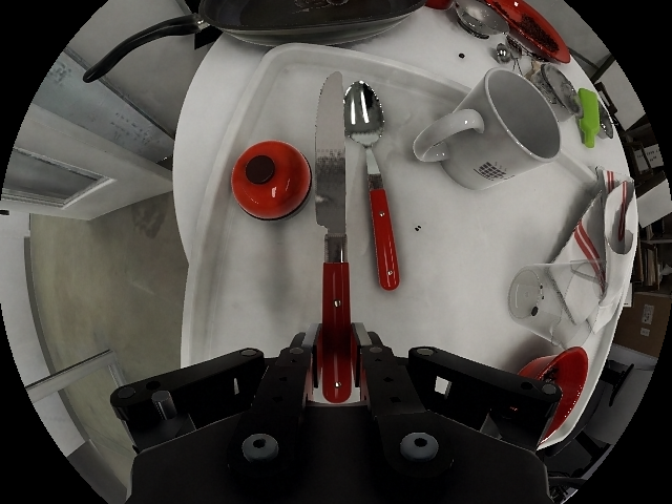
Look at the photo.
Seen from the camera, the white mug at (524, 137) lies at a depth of 5.9 inches.
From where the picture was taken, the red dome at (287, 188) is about 6.5 inches away.
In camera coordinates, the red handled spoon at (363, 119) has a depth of 7.7 inches.
